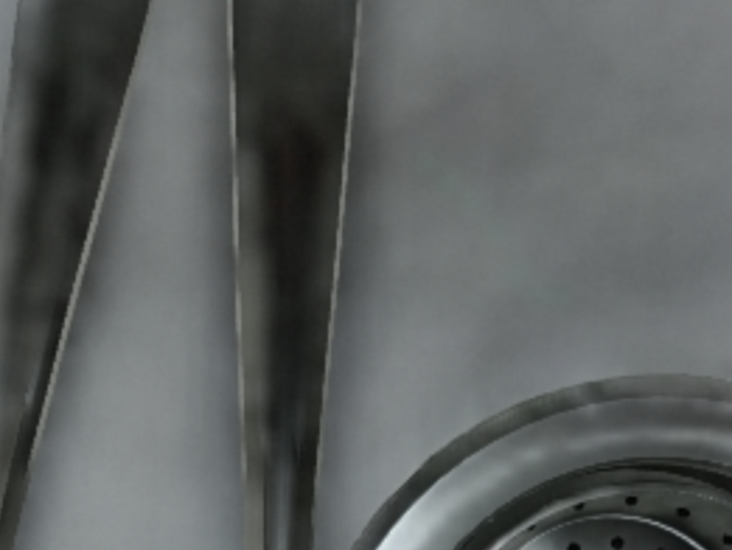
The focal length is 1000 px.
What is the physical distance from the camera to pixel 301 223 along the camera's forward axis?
0.149 meters

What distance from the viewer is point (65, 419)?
6.19 inches

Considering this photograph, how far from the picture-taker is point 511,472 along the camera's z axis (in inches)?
6.62

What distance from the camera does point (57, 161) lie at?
0.480 ft

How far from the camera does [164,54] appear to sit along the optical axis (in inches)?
5.82

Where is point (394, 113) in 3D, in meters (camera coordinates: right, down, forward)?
(0.004, -0.025, 0.152)

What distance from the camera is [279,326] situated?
150mm

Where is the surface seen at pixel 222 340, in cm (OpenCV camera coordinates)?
(-2.3, 1.0, 15.8)

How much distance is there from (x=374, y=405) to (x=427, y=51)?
5.6cm

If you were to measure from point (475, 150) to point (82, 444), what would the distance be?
76 millimetres

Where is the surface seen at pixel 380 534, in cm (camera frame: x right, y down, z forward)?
(0.2, 4.1, 16.7)

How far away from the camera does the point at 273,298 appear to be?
149mm

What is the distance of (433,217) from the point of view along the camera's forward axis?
0.514ft

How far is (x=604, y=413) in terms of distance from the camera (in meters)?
0.167
